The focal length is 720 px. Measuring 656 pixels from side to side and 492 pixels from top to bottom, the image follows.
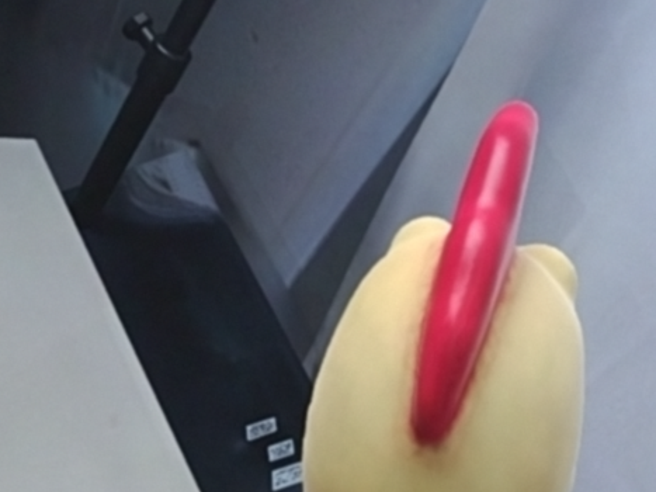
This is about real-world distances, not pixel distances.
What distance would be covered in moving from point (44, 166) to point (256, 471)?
0.988 ft

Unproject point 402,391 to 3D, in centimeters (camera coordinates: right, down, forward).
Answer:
(0.8, 1.6, 7.8)

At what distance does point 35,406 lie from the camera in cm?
42.8

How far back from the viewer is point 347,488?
0.082m

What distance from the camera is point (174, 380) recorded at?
2.091 ft

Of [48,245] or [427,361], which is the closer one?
[427,361]

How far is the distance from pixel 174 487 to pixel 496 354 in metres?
0.399

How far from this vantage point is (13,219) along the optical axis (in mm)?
512

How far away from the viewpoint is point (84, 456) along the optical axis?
0.422 metres

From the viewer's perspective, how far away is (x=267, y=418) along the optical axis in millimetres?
659

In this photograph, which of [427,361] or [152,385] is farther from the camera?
[152,385]

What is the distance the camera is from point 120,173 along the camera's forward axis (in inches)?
26.11

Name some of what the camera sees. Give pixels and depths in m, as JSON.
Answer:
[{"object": "yellow rubber chicken", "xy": [437, 402], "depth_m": 0.072}]

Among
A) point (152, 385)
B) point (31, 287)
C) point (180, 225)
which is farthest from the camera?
point (180, 225)

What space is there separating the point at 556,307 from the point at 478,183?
0.021 m

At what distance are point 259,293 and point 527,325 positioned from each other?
0.689 metres

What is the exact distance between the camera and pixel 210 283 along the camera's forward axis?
737mm

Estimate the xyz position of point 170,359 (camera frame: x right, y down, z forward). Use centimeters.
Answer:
(-14.1, 10.3, 65.0)
